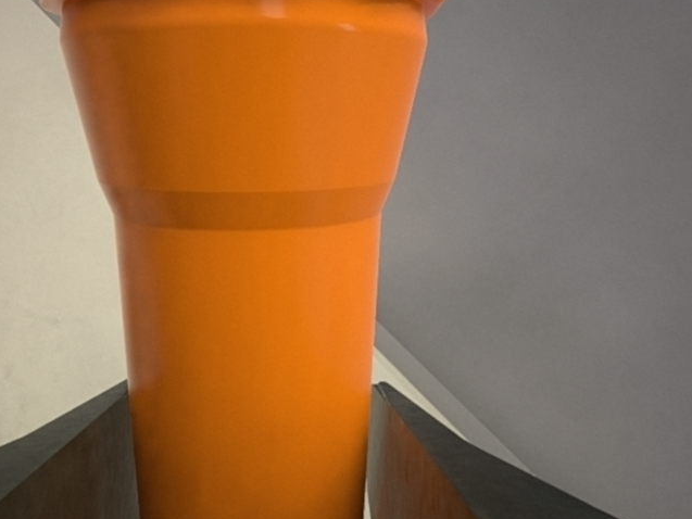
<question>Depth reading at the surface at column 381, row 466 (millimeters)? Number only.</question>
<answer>100</answer>
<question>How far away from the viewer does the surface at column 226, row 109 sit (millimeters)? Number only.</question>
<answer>68</answer>
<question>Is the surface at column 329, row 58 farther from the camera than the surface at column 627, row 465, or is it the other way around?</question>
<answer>surface at column 627, row 465</answer>
